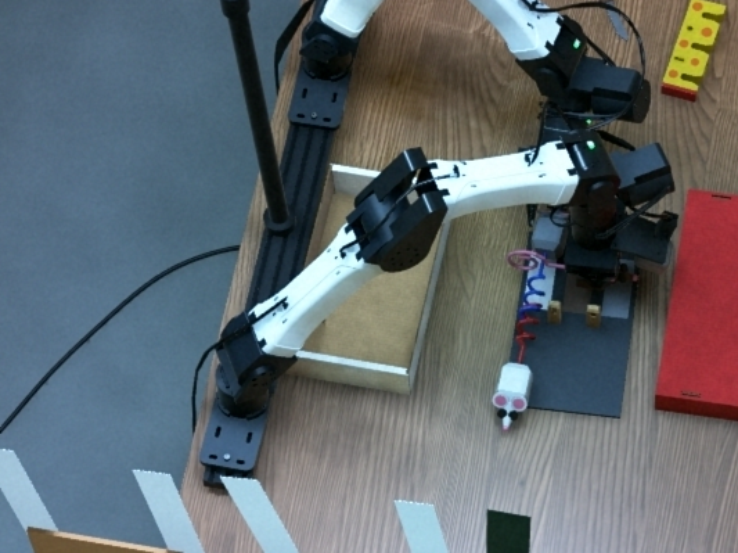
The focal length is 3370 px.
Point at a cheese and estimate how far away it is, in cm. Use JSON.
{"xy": [680, 64], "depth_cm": 444.4}
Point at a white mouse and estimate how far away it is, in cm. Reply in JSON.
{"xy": [508, 399], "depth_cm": 420.0}
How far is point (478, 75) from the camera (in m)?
4.471
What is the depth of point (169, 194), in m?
5.256
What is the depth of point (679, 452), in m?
4.202
